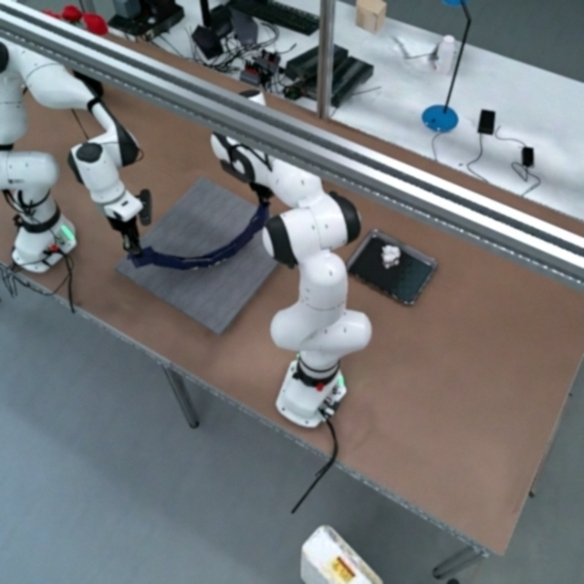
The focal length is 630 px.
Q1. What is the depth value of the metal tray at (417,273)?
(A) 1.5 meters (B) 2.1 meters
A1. (B) 2.1 meters

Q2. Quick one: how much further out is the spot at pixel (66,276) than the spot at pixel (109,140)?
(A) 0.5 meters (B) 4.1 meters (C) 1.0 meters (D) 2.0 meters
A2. (A) 0.5 meters

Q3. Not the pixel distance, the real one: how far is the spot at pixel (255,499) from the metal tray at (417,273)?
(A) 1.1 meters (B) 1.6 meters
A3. (A) 1.1 meters

